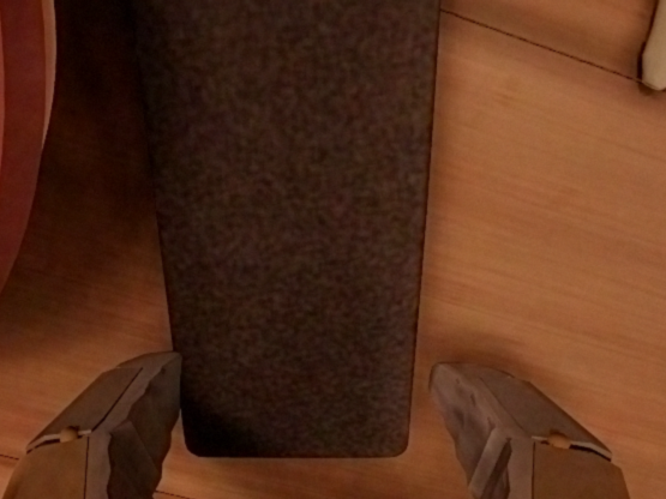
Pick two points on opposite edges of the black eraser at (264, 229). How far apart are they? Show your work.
Real size ~ 5.0 cm
Edge pixels: (158, 229), (425, 229)
Apparent size = 425 - 158 = 267 px
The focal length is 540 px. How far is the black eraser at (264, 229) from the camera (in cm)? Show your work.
Depth = focal length * real size / apparent size = 540 * 5.0 / 267 = 10.1 cm
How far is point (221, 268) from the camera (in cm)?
10.4
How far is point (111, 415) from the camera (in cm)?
9.4
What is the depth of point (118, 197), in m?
0.13
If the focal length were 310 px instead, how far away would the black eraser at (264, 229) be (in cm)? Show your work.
Depth = focal length * real size / apparent size = 310 * 5.0 / 267 = 5.8 cm
